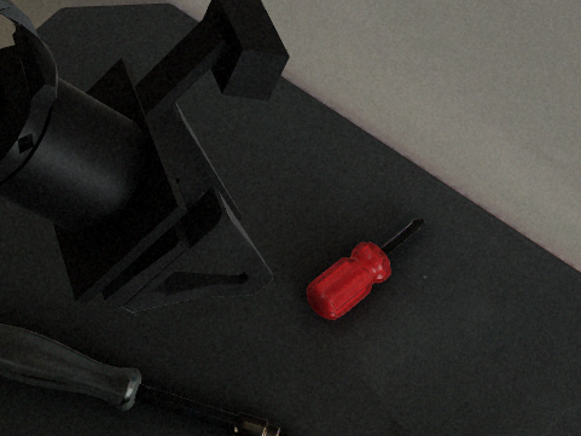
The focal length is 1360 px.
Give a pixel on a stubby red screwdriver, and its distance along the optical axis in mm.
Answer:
(369,267), 749 mm

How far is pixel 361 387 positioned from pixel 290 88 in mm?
202

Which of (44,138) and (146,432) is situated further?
(146,432)

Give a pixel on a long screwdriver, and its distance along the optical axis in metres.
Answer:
(126, 385), 0.700 metres

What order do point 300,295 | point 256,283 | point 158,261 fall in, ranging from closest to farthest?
point 158,261, point 256,283, point 300,295

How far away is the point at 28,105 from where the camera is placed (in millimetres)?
548

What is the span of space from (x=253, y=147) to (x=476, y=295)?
0.519 feet

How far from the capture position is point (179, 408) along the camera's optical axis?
70.5 centimetres

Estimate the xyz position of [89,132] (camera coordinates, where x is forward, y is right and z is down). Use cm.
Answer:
(57.2, -8.4, -3.6)

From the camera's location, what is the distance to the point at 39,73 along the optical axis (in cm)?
54.7

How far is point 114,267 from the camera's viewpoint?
0.582 meters

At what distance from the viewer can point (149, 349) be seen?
73.4 centimetres

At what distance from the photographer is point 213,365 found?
0.732 metres

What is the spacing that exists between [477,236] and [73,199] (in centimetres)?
29.1

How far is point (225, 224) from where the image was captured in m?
0.595

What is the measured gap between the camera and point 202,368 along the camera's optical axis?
0.731 meters

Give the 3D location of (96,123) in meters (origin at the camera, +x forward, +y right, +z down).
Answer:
(0.577, -0.082, -0.040)

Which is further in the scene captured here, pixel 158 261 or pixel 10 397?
pixel 10 397

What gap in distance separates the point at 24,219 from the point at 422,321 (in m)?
0.231
